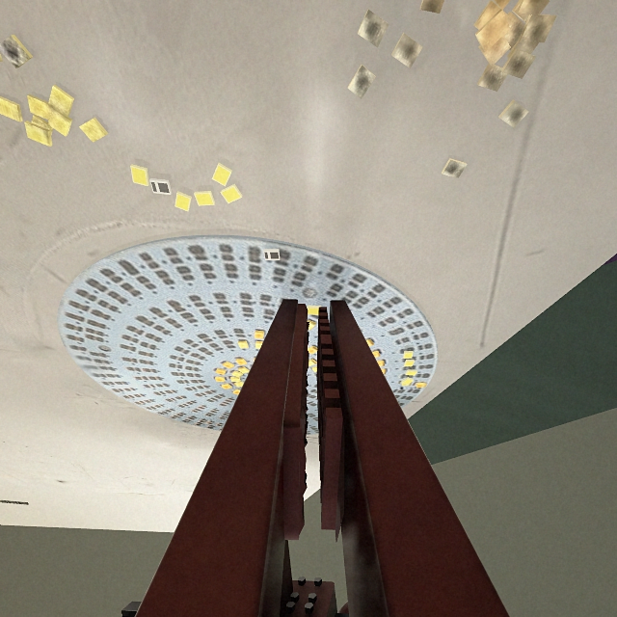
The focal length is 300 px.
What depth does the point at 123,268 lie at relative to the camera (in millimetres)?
78

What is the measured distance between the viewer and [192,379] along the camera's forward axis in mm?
124

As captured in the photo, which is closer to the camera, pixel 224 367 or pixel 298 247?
pixel 298 247

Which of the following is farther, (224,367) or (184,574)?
(224,367)

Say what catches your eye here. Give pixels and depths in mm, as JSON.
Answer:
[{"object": "tiny diamond-shaped chip", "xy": [362, 76], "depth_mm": 47}]

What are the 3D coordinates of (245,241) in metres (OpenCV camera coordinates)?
(-0.015, -0.016, 0.070)

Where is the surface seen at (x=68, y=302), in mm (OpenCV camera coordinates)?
(-71, -2, 89)

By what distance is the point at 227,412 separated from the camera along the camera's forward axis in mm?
150

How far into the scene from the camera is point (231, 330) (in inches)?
3.83

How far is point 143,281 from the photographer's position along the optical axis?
81 mm

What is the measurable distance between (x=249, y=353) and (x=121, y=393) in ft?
0.241

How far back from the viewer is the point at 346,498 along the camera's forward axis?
0.039 meters

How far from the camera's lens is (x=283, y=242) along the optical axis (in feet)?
0.233

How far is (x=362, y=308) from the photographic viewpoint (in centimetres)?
8.8

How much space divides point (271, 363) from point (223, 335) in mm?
59

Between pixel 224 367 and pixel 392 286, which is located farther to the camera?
pixel 224 367
